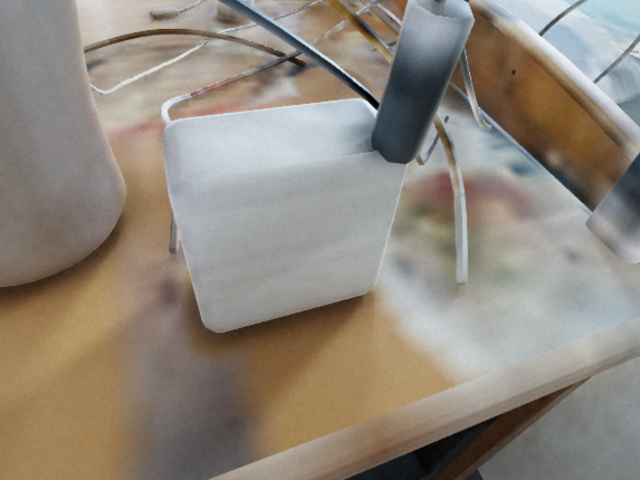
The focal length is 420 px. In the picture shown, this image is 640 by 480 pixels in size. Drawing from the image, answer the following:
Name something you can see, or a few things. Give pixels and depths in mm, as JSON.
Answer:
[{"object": "charger cord", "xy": [104, 44], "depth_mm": 234}, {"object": "white power adapter", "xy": [249, 241], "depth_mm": 99}, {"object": "white cord", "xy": [171, 102], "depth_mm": 199}]

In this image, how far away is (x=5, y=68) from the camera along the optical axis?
9.0 cm

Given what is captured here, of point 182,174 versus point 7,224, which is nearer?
point 182,174

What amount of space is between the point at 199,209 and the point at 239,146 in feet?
0.058

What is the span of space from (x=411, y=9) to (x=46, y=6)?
0.266 feet

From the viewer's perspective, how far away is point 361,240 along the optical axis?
4.47 inches

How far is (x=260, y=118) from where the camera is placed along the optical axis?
102 mm

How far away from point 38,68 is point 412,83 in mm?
86

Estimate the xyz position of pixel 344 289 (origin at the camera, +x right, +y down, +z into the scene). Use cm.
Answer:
(0.8, 1.5, 13.0)

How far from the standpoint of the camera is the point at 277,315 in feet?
0.420

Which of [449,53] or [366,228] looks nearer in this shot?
[449,53]

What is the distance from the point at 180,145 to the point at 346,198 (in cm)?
3.9

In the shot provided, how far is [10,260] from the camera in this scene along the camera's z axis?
123mm

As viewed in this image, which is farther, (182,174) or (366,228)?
(366,228)

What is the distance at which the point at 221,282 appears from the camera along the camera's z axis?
10.7 cm

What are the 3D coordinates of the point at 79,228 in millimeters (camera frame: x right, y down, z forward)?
(-74, -4, 131)

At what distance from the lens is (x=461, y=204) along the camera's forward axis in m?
0.154

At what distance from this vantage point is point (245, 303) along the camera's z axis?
4.62 inches
